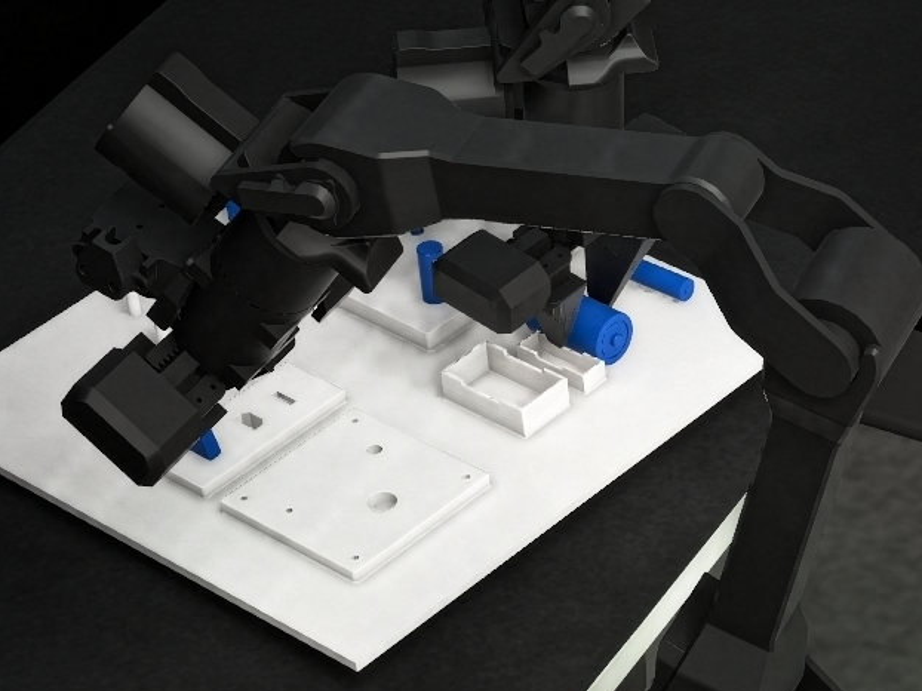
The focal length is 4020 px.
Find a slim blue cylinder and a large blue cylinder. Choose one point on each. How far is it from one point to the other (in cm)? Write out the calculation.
Slim blue cylinder: at (678, 286), depth ≈ 241.9 cm
Large blue cylinder: at (593, 319), depth ≈ 236.4 cm
Difference across the image ≈ 5.5 cm
Depth difference = 241.9 - 236.4 = 5.5 cm
Total distance = √(difference across the image² + depth difference²) = √(5.5² + 5.5²) = 7.8 cm
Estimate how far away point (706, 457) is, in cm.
234.7
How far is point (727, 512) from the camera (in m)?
2.308
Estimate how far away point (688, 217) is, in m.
1.811
